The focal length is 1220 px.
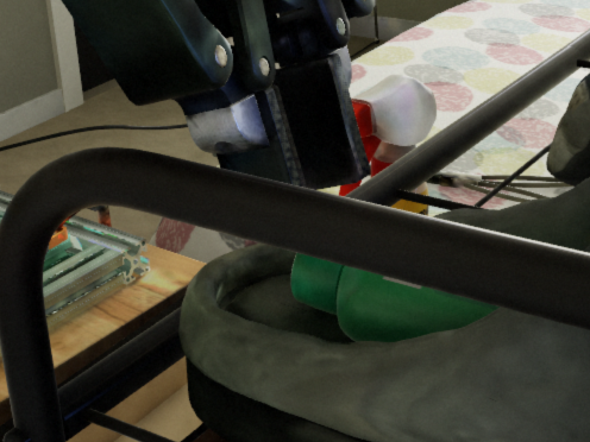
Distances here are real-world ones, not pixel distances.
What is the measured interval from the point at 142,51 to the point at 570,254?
0.388 ft

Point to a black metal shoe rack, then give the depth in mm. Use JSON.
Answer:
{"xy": [362, 221], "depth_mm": 253}

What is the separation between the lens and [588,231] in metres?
0.336

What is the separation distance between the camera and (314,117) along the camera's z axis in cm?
35.6

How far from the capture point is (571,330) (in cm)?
28.5

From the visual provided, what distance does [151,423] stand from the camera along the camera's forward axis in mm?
1110

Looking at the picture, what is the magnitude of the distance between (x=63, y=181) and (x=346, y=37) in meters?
0.102

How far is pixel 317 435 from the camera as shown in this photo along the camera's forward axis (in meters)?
0.319

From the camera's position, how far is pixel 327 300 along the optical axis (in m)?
0.346

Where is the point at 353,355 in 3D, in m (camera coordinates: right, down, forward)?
(0.015, 0.034, 0.312)

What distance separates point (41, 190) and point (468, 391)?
11.5 cm

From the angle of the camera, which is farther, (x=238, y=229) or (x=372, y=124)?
(x=372, y=124)

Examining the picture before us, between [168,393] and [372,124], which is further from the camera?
[168,393]

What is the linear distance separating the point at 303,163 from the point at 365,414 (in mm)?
90

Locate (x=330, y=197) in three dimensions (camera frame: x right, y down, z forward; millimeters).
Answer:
(7, -5, 260)

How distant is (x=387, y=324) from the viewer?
1.077ft

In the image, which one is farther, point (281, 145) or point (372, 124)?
point (372, 124)

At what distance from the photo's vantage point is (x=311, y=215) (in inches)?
10.17
